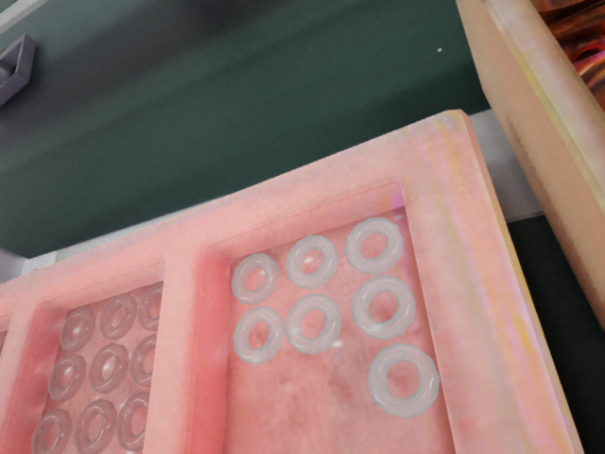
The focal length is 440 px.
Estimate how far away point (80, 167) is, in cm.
30.7
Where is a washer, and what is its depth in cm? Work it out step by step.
Location: (295, 336)
Opposite edges: (294, 347), (332, 300)
Apparent size = √((332 - 294)² + (347 - 300)²) = 60 px
Physical size ≈ 1.6 cm
Distance from the camera = focal length · physical size / apparent size = 440 · 1.6 / 60 = 11.7 cm
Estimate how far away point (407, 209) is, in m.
0.112
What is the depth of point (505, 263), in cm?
9.4
